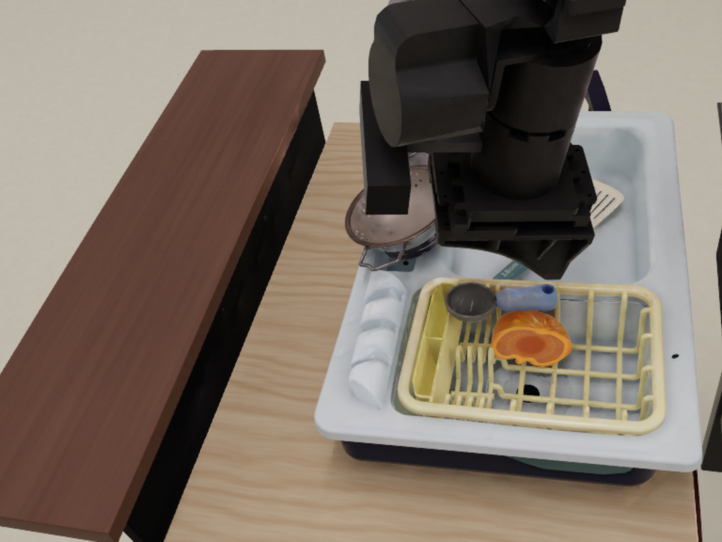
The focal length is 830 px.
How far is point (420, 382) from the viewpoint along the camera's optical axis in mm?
626

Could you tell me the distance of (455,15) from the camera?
42.0 centimetres

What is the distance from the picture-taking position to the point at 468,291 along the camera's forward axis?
66.3cm

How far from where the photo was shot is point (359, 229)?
73.0cm

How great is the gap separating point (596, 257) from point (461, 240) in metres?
0.284

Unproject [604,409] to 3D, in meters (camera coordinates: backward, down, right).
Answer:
(-0.642, 0.107, 0.189)

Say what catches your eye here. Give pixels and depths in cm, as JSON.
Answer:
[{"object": "yellow dish drainer", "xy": [433, 368], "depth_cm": 65.8}, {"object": "blue-handled utensil", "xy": [482, 299], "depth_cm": 66.1}]

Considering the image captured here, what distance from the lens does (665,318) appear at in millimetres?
627

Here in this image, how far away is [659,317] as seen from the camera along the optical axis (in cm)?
62.0

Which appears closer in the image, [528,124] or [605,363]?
[528,124]

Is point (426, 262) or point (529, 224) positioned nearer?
point (529, 224)

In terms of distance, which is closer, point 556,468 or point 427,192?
point 556,468

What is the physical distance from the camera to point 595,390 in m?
0.656

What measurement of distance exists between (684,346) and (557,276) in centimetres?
10.9

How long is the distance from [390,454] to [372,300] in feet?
0.400

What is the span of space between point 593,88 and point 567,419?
0.480m

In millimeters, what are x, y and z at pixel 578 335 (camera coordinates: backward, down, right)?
(-684, 53, 179)

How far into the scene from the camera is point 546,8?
0.426 meters
